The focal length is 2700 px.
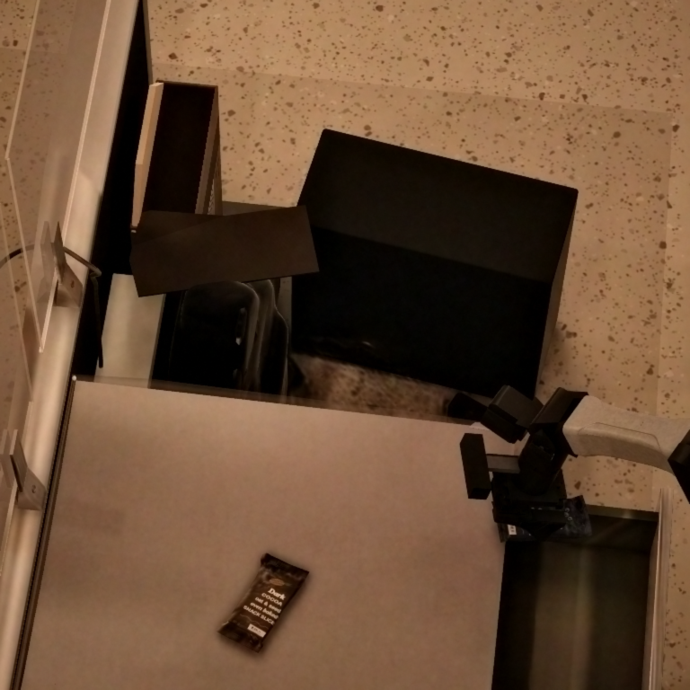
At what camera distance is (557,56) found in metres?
5.236

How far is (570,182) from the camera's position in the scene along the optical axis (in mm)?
5085

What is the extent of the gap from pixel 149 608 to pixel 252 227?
2.726 ft

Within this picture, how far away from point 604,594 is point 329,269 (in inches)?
36.44

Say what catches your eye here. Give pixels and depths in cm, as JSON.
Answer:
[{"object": "black computer case", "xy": [489, 314], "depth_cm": 460.2}, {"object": "dark brown snack bar", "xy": [240, 626], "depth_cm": 364.3}]

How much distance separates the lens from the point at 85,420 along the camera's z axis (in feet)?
12.526

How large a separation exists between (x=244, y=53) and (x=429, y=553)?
175.7 centimetres

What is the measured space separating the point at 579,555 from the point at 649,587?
0.115 metres

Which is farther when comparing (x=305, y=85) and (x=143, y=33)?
(x=305, y=85)

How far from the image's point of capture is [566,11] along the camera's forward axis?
17.365 ft

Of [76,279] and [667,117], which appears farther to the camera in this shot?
[667,117]

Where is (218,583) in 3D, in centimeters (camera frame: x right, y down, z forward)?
(-17.2, 32.6, 369.2)

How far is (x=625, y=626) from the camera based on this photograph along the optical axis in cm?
392.7

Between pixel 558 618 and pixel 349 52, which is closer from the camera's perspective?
pixel 558 618

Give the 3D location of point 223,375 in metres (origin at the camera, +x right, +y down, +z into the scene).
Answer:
(-0.187, 0.048, 4.150)

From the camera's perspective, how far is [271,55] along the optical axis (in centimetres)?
522.5

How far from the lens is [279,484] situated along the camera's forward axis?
12.374 feet

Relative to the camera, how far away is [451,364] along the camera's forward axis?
4777mm
